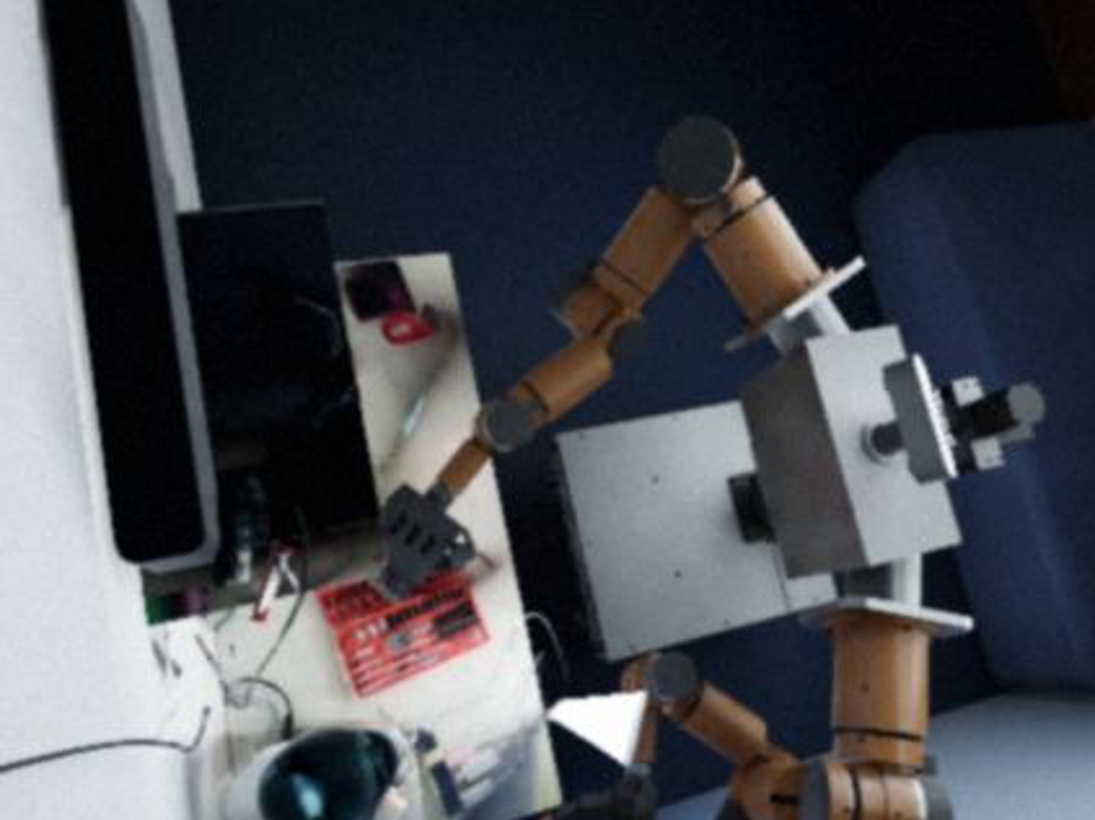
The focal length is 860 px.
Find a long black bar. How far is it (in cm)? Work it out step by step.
Pixel: (172, 435)
Edges: (77, 266), (181, 253)
Apparent size = √((181 − 77)² + (266 − 253)²) = 105 px
Actual size ≈ 12.9 cm
Depth = focal length × actual size / apparent size = 860 × 12.9 / 105 = 105.7 cm
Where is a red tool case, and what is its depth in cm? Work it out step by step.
Pixel: (342, 632)
Edges: (334, 647), (473, 596)
Apparent size = √((473 − 334)² + (647 − 596)²) = 148 px
Actual size ≈ 24.5 cm
Depth = focal length × actual size / apparent size = 860 × 24.5 / 148 = 142.4 cm
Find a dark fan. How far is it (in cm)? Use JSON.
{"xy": [314, 810], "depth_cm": 107.4}
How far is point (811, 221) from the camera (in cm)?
285.5
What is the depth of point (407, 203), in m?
2.48
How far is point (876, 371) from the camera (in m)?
1.27
